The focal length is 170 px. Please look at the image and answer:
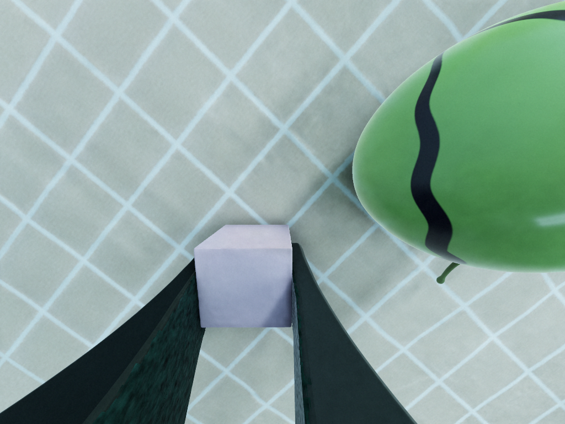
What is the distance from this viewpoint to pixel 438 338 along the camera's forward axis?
11.5 centimetres

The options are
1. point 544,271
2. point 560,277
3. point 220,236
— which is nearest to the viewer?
point 544,271

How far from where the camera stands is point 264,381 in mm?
118

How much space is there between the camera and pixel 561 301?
11.2 centimetres

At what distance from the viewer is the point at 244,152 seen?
0.320 feet

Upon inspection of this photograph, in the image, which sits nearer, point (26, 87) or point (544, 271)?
point (544, 271)

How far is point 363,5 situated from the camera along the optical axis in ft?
0.287

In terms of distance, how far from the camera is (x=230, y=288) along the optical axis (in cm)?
6.9

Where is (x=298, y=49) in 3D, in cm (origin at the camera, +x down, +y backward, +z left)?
(-8.6, -9.1, -0.8)

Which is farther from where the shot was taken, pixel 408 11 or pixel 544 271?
pixel 408 11

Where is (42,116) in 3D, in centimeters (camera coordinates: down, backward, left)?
(-5.3, -9.4, 13.3)

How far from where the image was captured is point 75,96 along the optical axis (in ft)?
0.304

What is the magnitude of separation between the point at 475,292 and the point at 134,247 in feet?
0.697

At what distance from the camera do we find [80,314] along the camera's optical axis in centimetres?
11.2

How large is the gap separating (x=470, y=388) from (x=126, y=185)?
10.50 inches

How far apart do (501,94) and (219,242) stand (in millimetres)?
88

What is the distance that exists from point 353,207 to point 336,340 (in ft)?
0.240
